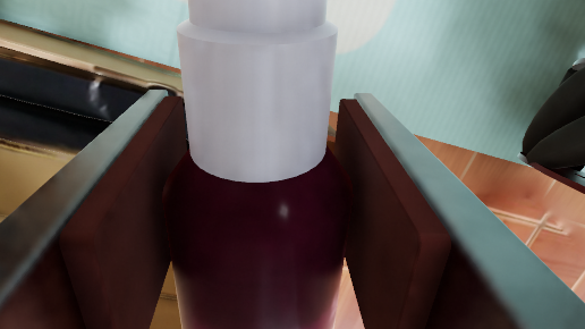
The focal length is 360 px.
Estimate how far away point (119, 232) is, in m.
0.040
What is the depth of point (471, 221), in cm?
3.5
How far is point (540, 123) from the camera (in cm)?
25.6
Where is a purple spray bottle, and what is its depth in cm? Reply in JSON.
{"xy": [234, 255], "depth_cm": 4.7}
